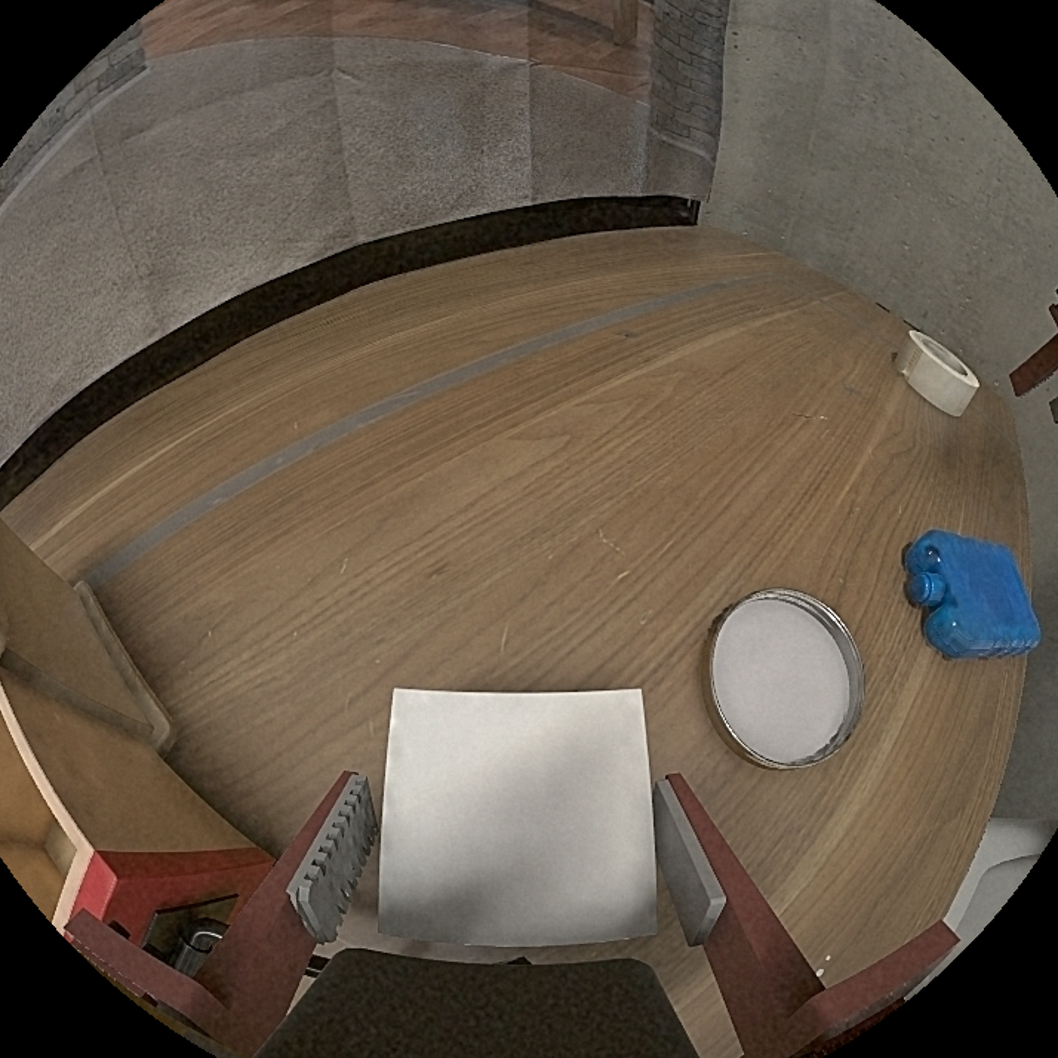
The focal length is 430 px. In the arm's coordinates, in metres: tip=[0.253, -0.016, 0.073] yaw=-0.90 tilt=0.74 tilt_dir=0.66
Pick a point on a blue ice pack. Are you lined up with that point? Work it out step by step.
Blue ice pack: pixel (987, 581)
Spot straight below the gripper: (513, 810)
Offset right in the image ≈ 0.306 m
Offset up in the image ≈ 0.064 m
Image right, in the arm's axes = (cos(yaw), sin(yaw)) = (cos(-0.90), sin(-0.90)) = (0.622, -0.783)
Image up, in the arm's axes = (-sin(yaw), cos(yaw)) = (0.783, 0.622)
Move = offset right × image right + offset up × image up = 0.306 × (0.622, -0.783) + 0.064 × (0.783, 0.622) = (0.240, -0.200) m
New position = tip + move = (0.253, -0.016) + (0.240, -0.200) = (0.493, -0.216) m
Distance to move = √(0.240² + (-0.200)²) = 0.312 m
Lined up (within 0.02 m)? 0.312 ≥ 0.02, so no
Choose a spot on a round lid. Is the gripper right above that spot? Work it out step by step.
Round lid: pixel (763, 691)
Spot straight below the gripper: (513, 810)
Offset right in the image ≈ 0.110 m
Offset up in the image ≈ 0.039 m
Image right, in the arm's axes = (cos(yaw), sin(yaw)) = (cos(-0.90), sin(-0.90)) = (0.622, -0.783)
Image up, in the arm's axes = (-sin(yaw), cos(yaw)) = (0.783, 0.622)
Move = offset right × image right + offset up × image up = 0.110 × (0.622, -0.783) + 0.039 × (0.783, 0.622) = (0.099, -0.062) m
New position = tip + move = (0.253, -0.016) + (0.099, -0.062) = (0.352, -0.078) m
Distance to move = √(0.099² + (-0.062)²) = 0.117 m
Lined up (within 0.02 m)? 0.117 ≥ 0.02, so no
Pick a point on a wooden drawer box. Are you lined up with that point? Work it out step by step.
Wooden drawer box: pixel (73, 639)
Spot straight below the gripper: (513, 810)
Offset right in the image ≈ -0.211 m
Offset up in the image ≈ 0.031 m
Image right, in the arm's axes = (cos(yaw), sin(yaw)) = (cos(-0.90), sin(-0.90)) = (0.622, -0.783)
Image up, in the arm's axes = (-sin(yaw), cos(yaw)) = (0.783, 0.622)
Move = offset right × image right + offset up × image up = -0.211 × (0.622, -0.783) + 0.031 × (0.783, 0.622) = (-0.107, 0.184) m
New position = tip + move = (0.253, -0.016) + (-0.107, 0.184) = (0.146, 0.168) m
Distance to move = √((-0.107)² + 0.184²) = 0.213 m
Lined up (within 0.02 m)? 0.213 ≥ 0.02, so no
